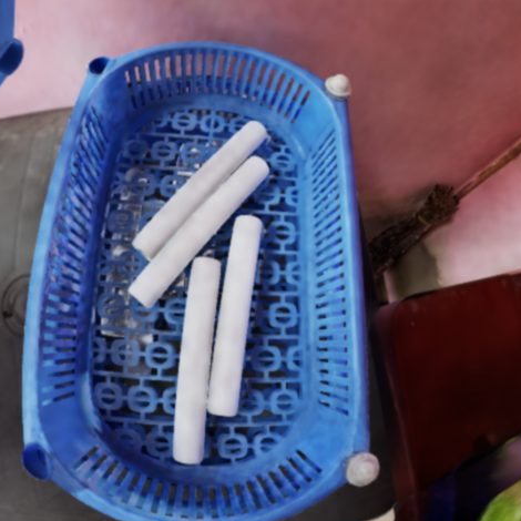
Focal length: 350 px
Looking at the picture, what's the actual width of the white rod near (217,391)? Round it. 2 centimetres.
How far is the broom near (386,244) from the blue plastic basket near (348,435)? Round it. 70 centimetres.
